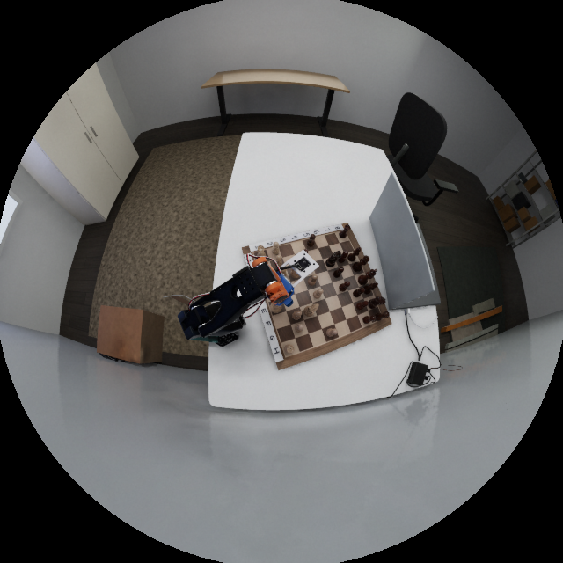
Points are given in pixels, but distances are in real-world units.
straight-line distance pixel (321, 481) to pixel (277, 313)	0.426 m.
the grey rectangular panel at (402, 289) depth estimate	0.484 m.
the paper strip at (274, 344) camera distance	0.516 m.
